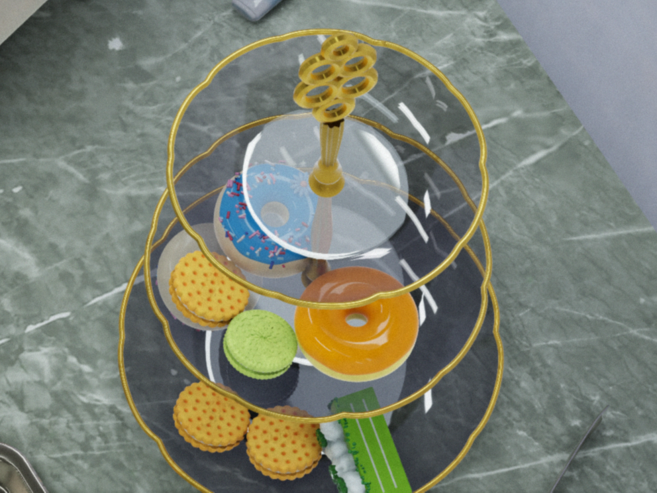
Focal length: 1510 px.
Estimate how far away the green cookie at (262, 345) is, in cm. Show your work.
True size ~ 4.0 cm
Opposite edges: (226, 331), (293, 358)
Size in the image = sqrt((293 - 226)**2 + (358 - 331)**2) = 72 px
Depth = focal length * true size / size in the image = 1510 * 4.0 / 72 = 83.9 cm
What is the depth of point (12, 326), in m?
0.984
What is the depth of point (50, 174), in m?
1.043
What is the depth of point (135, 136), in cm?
106.2
